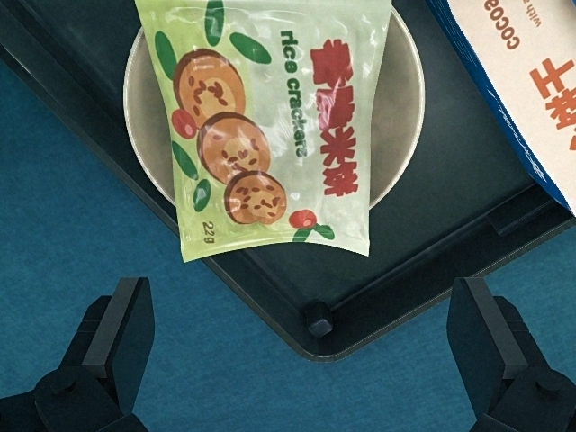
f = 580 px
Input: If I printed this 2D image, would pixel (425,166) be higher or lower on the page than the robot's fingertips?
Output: Higher.
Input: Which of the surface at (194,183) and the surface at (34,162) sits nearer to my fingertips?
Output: The surface at (194,183).
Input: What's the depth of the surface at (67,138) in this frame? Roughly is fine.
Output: 30 centimeters.
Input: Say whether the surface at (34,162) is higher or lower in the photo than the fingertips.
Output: Higher.
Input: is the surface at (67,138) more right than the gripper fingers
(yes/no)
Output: No.
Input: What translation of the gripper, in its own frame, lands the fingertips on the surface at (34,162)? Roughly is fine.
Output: Left by 14 centimeters, down by 2 centimeters, forward by 14 centimeters.
